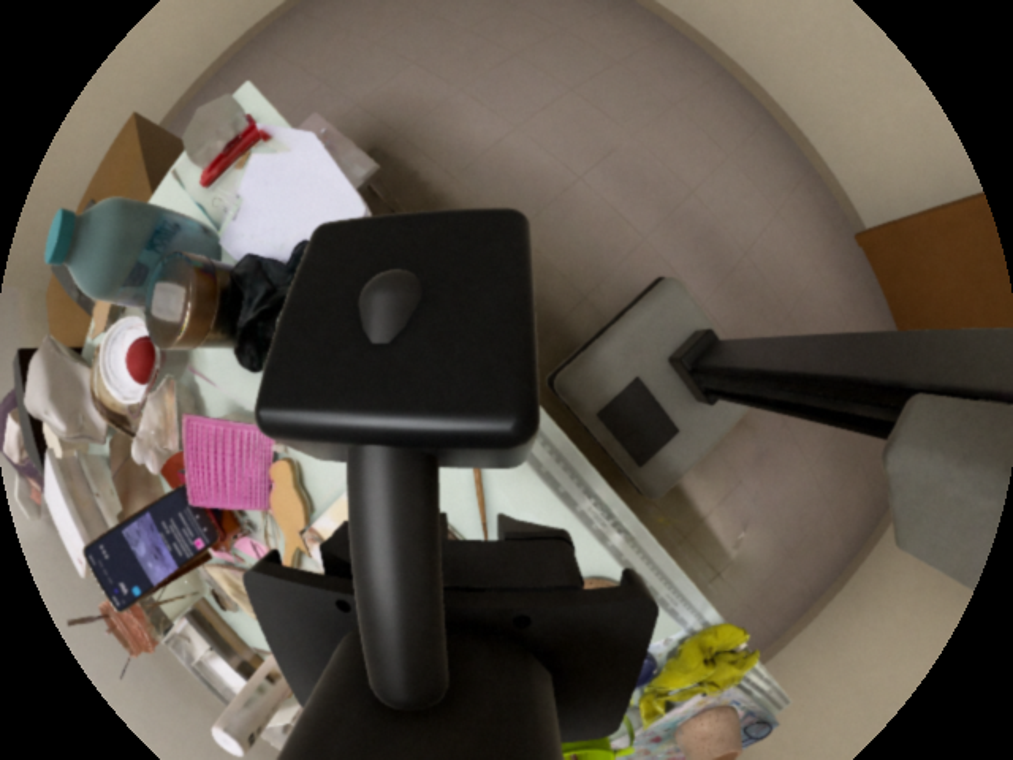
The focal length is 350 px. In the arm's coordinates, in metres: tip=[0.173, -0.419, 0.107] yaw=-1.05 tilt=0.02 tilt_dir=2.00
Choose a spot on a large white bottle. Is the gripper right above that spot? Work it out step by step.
Large white bottle: at (268, 702)
Going straight down, the gripper lands at: (490, 454)
Error right in the picture ≈ -0.231 m
Error up in the picture ≈ -0.263 m
Picture right, in the arm's axes = (cos(yaw), sin(yaw)) = (cos(-1.05), sin(-1.05)) = (0.498, -0.867)
Picture up, in the arm's axes = (-sin(yaw), cos(yaw)) = (0.867, 0.498)
Move = error right × picture right + error up × picture up = -0.231 × (0.498, -0.867) + (-0.263) × (0.867, 0.498) = (-0.343, 0.069) m
New position = tip + move = (0.173, -0.419) + (-0.343, 0.069) = (-0.170, -0.350) m
Length of the move = √((-0.343)² + 0.069²) = 0.350 m
Lined up (within 0.02 m)? 0.350 ≥ 0.02, so no
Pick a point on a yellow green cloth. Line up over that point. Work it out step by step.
Yellow green cloth: at (678, 672)
Going straight down, the gripper lands at: (490, 454)
Error right in the picture ≈ 0.214 m
Error up in the picture ≈ -0.275 m
Picture right, in the arm's axes = (cos(yaw), sin(yaw)) = (cos(-1.05), sin(-1.05)) = (0.498, -0.867)
Picture up, in the arm's axes = (-sin(yaw), cos(yaw)) = (0.867, 0.498)
Move = error right × picture right + error up × picture up = 0.214 × (0.498, -0.867) + (-0.275) × (0.867, 0.498) = (-0.132, -0.322) m
New position = tip + move = (0.173, -0.419) + (-0.132, -0.322) = (0.041, -0.741) m
Length of the move = √((-0.132)² + (-0.322)²) = 0.348 m
Lined up already (within 0.02 m)? 0.348 ≥ 0.02, so no
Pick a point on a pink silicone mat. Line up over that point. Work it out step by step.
Pink silicone mat: at (242, 467)
Going straight down, the gripper lands at: (490, 454)
Error right in the picture ≈ -0.249 m
Error up in the picture ≈ -0.022 m
Picture right, in the arm's axes = (cos(yaw), sin(yaw)) = (cos(-1.05), sin(-1.05)) = (0.498, -0.867)
Picture up, in the arm's axes = (-sin(yaw), cos(yaw)) = (0.867, 0.498)
Move = error right × picture right + error up × picture up = -0.249 × (0.498, -0.867) + (-0.022) × (0.867, 0.498) = (-0.143, 0.205) m
New position = tip + move = (0.173, -0.419) + (-0.143, 0.205) = (0.030, -0.214) m
Length of the move = √((-0.143)² + 0.205²) = 0.250 m
Lined up already (within 0.02 m)? 0.250 ≥ 0.02, so no
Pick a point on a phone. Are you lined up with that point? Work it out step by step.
Phone: at (187, 528)
Going straight down, the gripper lands at: (490, 454)
Error right in the picture ≈ -0.320 m
Error up in the picture ≈ -0.087 m
Picture right, in the arm's axes = (cos(yaw), sin(yaw)) = (cos(-1.05), sin(-1.05)) = (0.498, -0.867)
Picture up, in the arm's axes = (-sin(yaw), cos(yaw)) = (0.867, 0.498)
Move = error right × picture right + error up × picture up = -0.320 × (0.498, -0.867) + (-0.087) × (0.867, 0.498) = (-0.235, 0.234) m
New position = tip + move = (0.173, -0.419) + (-0.235, 0.234) = (-0.062, -0.185) m
Length of the move = √((-0.235)² + 0.234²) = 0.332 m
Lined up (within 0.02 m)? 0.332 ≥ 0.02, so no
